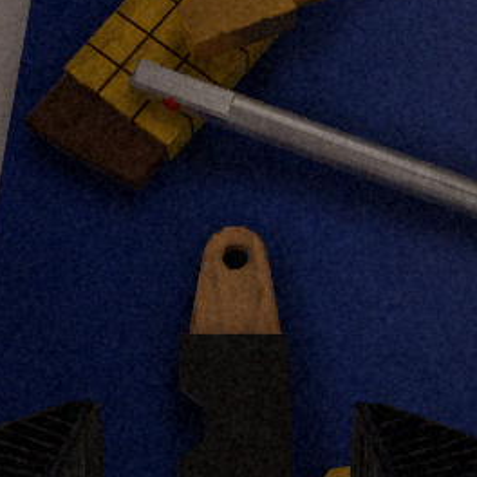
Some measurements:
### Are my fingertips within 19 millimetres of the yoke at <239, 382>? (Y/N)
N

### find the forward offset of the pin at <270, 2> from the fingertips along the tool axis
(Unit: millimeters)
70 millimetres

### how far is the point at <448, 40> in front of gripper along the direction its pointing
(Unit: millimeters)
88 millimetres

### how far sideways is the pin at <270, 2> from the tool tip
(Unit: millimeters)
Right 8 millimetres

